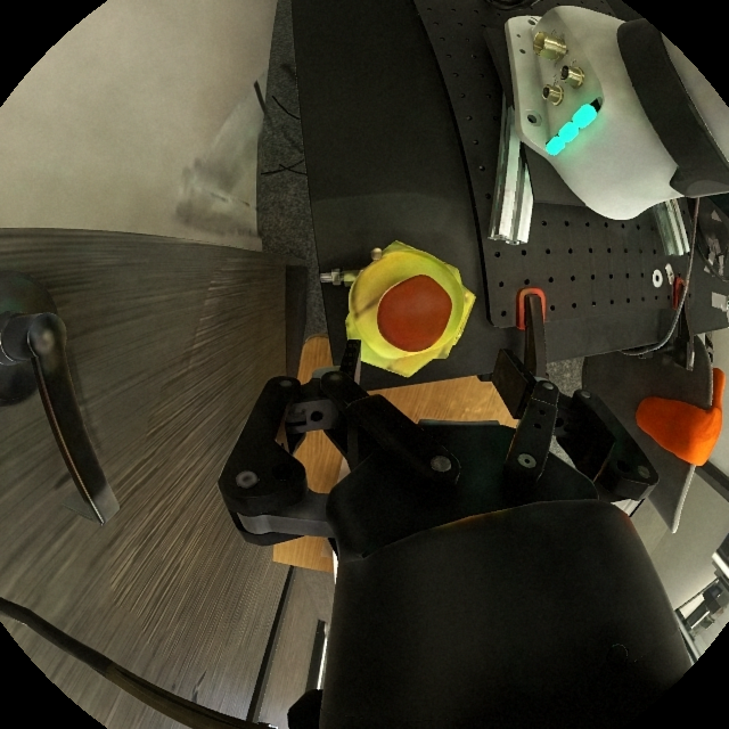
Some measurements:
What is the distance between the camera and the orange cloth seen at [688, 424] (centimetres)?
24.7 cm
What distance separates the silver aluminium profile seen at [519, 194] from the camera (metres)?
0.197 m
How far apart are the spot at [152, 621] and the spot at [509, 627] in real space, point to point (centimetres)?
42.8 cm
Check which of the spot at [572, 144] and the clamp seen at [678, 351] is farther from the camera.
the clamp seen at [678, 351]
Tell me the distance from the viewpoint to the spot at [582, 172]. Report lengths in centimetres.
15.8 cm
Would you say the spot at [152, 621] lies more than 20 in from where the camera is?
no
